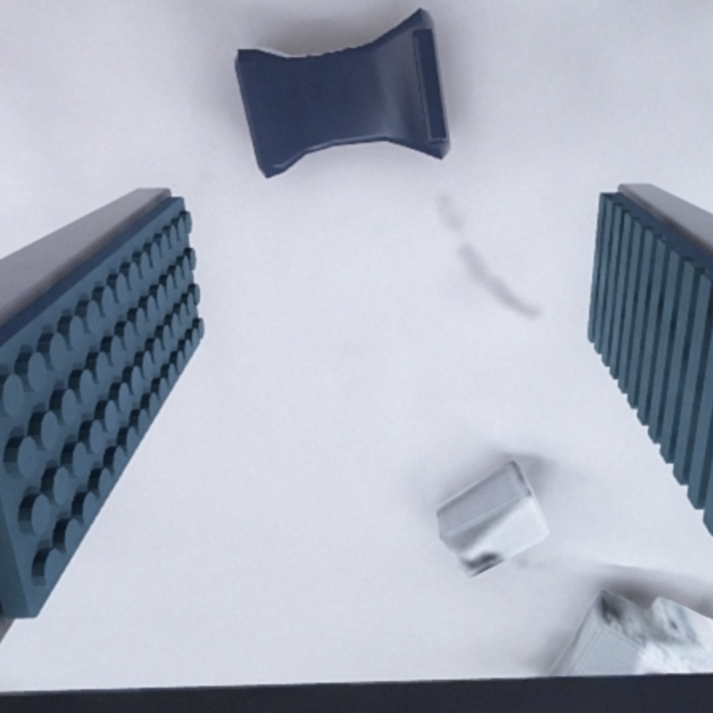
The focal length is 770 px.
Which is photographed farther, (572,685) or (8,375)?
(8,375)

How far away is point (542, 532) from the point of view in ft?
0.529

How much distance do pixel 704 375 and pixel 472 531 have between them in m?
0.097

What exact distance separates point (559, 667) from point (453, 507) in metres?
0.054

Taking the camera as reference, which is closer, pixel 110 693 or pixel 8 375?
pixel 110 693

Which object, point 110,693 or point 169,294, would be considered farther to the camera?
point 169,294

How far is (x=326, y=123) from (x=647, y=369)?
0.241ft

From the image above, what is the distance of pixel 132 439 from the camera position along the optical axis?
84mm

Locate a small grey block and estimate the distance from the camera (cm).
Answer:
(510, 529), 16.1 cm

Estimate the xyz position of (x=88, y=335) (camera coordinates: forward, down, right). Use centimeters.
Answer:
(7.5, -0.2, -2.5)

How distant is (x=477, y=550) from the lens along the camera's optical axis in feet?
0.539

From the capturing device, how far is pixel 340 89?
13.1 centimetres

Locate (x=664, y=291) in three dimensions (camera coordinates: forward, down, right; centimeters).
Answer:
(8.2, -0.7, 3.4)

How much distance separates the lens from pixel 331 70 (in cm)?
13.0

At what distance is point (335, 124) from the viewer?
0.134 metres

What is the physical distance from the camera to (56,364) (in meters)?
0.066

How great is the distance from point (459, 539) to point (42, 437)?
11.5cm

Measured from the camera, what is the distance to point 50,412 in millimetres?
65
